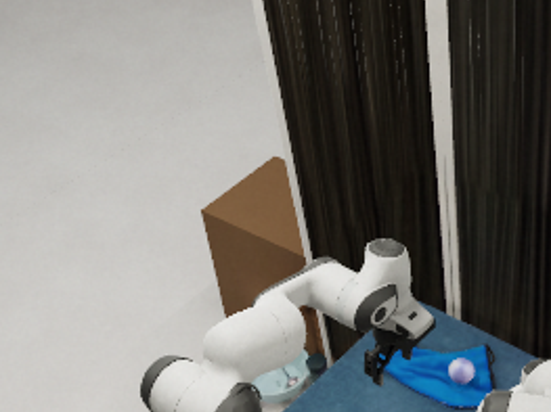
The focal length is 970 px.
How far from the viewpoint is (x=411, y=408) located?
230.1 cm

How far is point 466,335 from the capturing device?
8.080ft

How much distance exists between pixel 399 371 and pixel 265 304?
34.34 inches

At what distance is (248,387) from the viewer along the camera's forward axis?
4.959ft

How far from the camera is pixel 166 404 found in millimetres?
1523

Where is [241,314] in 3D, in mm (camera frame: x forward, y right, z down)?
(1574, -54, 176)

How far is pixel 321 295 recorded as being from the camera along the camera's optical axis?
1794 millimetres

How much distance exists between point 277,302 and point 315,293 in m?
0.182

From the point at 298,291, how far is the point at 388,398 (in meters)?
0.687

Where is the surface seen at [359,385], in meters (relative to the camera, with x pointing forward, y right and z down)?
(2.380, 0.206, 0.444)

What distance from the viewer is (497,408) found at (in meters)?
1.397

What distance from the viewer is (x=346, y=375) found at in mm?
2413

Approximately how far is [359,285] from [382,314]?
70mm

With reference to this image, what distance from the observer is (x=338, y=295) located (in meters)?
1.771

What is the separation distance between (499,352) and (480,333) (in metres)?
0.080

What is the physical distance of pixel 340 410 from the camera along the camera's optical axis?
2.326m

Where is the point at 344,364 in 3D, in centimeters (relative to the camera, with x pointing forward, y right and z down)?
(244.1, 17.4, 40.2)
